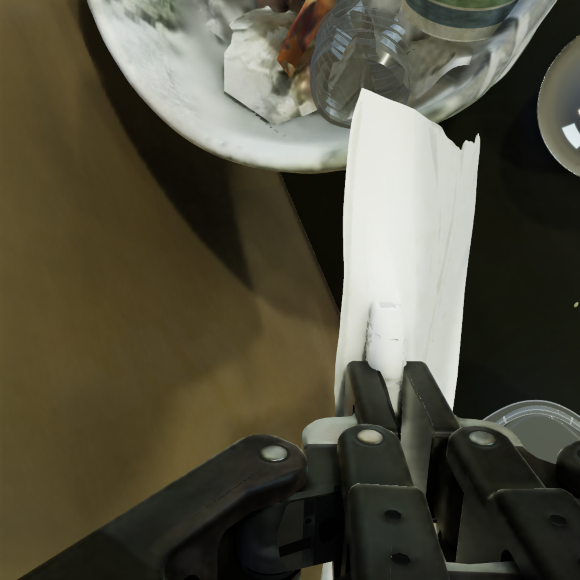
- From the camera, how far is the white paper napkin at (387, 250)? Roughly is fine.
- 17 cm.
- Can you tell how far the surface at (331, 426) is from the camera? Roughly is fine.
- 14 cm.
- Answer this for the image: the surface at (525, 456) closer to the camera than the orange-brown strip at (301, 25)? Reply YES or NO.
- YES.
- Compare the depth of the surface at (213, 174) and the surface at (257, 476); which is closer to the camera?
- The surface at (257, 476).
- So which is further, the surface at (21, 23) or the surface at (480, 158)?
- The surface at (480, 158).
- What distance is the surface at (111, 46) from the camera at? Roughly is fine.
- 40 cm.
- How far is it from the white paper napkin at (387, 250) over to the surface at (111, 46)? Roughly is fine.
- 29 cm.
